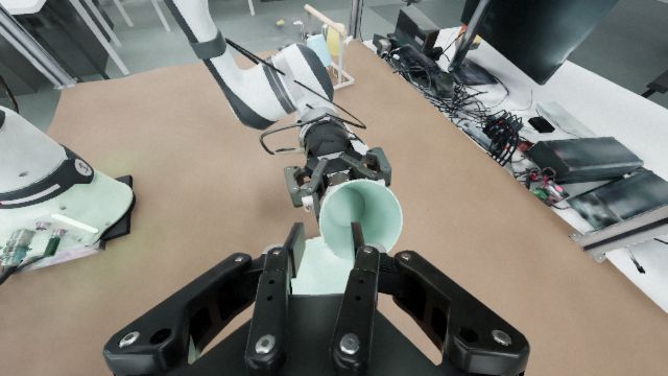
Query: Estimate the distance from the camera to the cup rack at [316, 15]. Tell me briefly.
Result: Around 0.738 m.
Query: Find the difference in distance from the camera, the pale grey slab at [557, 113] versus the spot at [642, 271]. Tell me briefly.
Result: About 0.369 m further away.
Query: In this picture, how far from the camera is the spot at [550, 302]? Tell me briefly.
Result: 0.431 m, roughly.
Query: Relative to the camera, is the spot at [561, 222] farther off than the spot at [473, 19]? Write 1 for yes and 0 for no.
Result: 0
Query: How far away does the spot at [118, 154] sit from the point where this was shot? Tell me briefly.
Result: About 0.593 m from the camera.
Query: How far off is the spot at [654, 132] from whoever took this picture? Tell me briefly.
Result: 0.779 m, roughly.
